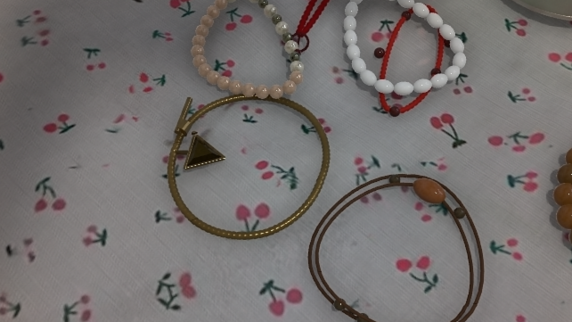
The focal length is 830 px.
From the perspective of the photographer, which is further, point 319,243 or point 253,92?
point 253,92

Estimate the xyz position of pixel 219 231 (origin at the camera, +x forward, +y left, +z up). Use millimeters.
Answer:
(356, 28, -30)

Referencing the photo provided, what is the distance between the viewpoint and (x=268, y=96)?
398mm

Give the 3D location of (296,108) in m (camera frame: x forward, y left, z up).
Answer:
(0.394, -0.005, 0.025)

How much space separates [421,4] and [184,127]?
140mm

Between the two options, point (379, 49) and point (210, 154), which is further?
point (379, 49)

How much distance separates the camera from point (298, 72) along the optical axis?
39.6 centimetres

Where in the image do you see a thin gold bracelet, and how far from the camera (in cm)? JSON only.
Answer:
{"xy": [195, 160], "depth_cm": 37.0}

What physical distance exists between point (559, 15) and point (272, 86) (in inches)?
5.89

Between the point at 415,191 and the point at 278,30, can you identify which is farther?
the point at 278,30

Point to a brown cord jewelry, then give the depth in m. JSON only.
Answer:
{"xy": [437, 193], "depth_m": 0.360}

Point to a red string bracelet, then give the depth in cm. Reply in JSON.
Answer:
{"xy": [404, 16], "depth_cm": 42.6}

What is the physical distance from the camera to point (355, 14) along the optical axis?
0.42 m

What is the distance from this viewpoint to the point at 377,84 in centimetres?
39.6

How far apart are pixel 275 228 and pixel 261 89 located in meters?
0.07

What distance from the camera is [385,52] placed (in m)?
0.42

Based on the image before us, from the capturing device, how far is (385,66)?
0.41 metres

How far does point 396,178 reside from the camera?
1.205ft

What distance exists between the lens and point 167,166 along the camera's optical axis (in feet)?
1.22
